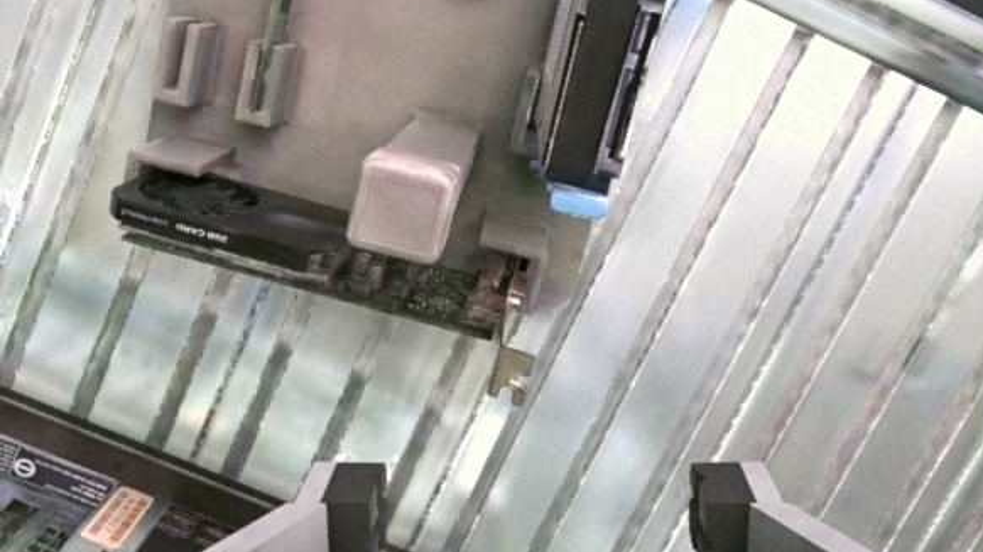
<question>How far must the arm move sideways so the gripper is aligned with the graphics card?</question>
<answer>left 8.0 cm</answer>
<question>Report the distance the spot at [615, 200] lies ahead of the fingertips along the gripper's heading.</question>
<answer>24.2 cm</answer>
<question>which way to nudge the arm for the spot at [284, 350], left or right</question>
<answer>left</answer>
<question>how much do we shift the wrist sideways to center the fingers on the spot at [615, 200]</question>
<answer>right 3.8 cm</answer>
<question>how far ahead of the gripper tips is the graphics card along its axis</question>
<answer>15.7 cm</answer>
<question>In the wrist-mounted camera's picture, how far above or below the tool's aim does the spot at [615, 200] appear?</question>
<answer>up 0.4 cm</answer>
<question>How far from the camera would you say the spot at [284, 350] is?</question>
<answer>43.0 cm</answer>
